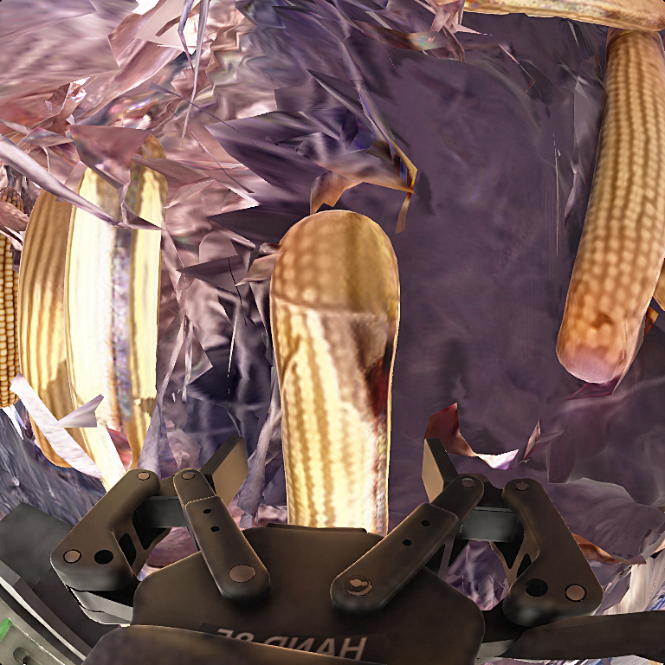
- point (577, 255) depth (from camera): 15 centimetres
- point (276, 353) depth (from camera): 14 centimetres
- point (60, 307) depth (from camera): 15 centimetres
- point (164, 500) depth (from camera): 10 centimetres
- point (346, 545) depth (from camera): 7 centimetres
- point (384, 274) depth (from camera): 12 centimetres
